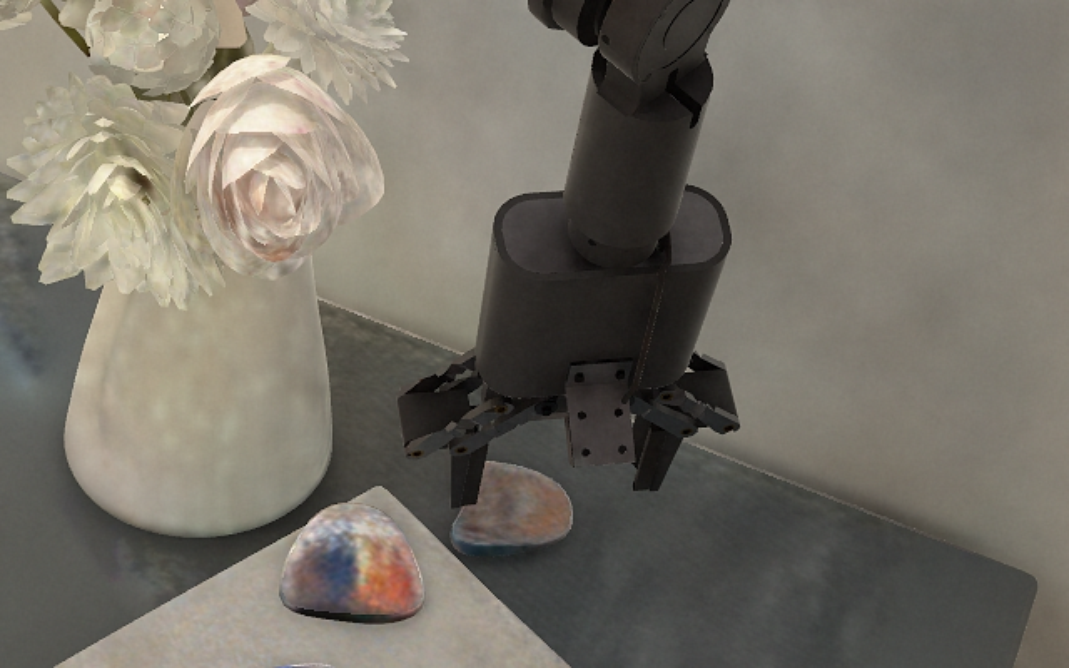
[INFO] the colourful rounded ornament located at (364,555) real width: 2 inches
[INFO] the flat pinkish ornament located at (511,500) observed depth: 50 inches
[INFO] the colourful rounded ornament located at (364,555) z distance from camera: 44 inches
